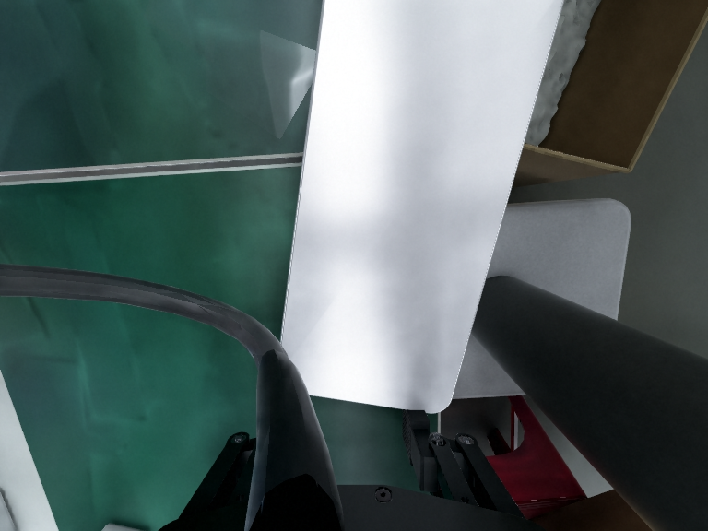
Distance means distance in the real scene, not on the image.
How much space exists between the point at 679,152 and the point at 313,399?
1279mm

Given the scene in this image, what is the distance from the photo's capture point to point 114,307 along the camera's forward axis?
115 millimetres

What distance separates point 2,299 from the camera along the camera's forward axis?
0.114 m

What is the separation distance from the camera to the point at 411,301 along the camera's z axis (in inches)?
4.12

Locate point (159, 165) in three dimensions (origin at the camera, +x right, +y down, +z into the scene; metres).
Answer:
(-0.076, -0.039, 0.103)

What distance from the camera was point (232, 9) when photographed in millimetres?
93

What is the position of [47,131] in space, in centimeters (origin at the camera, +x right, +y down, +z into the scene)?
(-11.7, -5.1, 10.1)

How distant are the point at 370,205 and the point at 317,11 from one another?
0.228 feet

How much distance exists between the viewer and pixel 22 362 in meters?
0.120

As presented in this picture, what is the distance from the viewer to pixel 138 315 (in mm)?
116

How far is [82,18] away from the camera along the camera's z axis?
9.3cm

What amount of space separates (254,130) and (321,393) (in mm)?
109

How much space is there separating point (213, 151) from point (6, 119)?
78 millimetres

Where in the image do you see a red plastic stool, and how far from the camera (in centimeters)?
[548,483], 54.3 centimeters

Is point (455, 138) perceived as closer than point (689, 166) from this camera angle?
Yes

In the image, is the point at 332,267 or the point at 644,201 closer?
the point at 332,267

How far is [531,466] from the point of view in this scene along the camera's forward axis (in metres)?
0.577

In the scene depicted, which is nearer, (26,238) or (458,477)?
(458,477)
